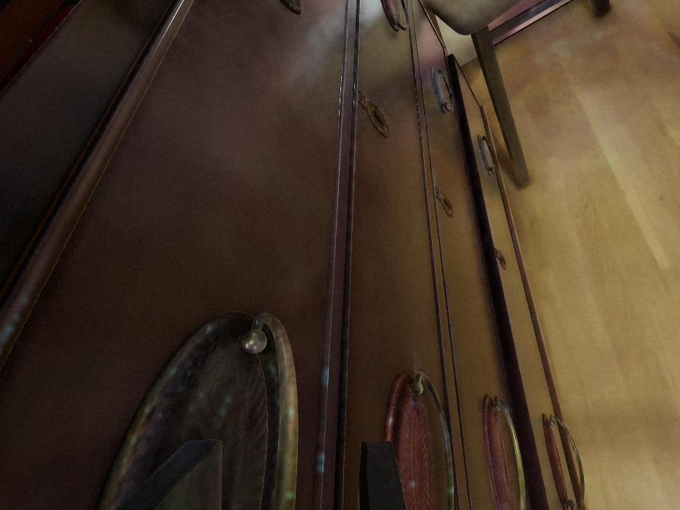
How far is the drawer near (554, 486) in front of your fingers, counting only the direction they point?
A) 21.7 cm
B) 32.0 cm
B) 32.0 cm

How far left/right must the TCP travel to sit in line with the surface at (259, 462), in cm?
Left: 1.5 cm.

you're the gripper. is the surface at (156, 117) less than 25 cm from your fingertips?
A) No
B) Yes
B) Yes

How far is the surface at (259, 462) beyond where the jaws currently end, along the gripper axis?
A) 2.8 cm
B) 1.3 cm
A) 2.8 cm

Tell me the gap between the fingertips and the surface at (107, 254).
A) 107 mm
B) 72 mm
B) 72 mm

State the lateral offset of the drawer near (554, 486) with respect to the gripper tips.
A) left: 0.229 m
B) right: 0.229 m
B) right: 0.229 m

